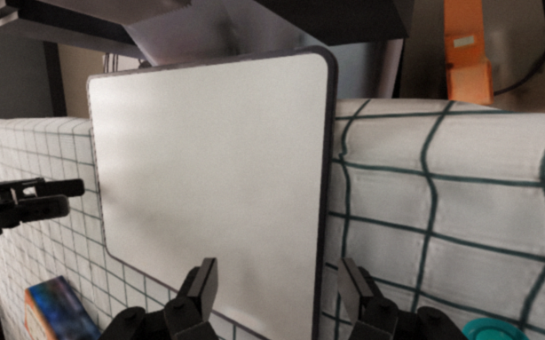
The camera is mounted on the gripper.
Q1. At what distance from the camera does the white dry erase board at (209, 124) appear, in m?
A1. 0.219 m from the camera.

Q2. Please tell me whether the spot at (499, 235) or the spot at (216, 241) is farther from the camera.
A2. I'd go with the spot at (216, 241).

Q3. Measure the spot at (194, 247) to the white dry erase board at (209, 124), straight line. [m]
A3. About 0.117 m, straight-line.

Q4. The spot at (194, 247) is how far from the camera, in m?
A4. Its depth is about 0.253 m.

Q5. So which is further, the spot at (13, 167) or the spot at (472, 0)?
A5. The spot at (472, 0) sits farther back.

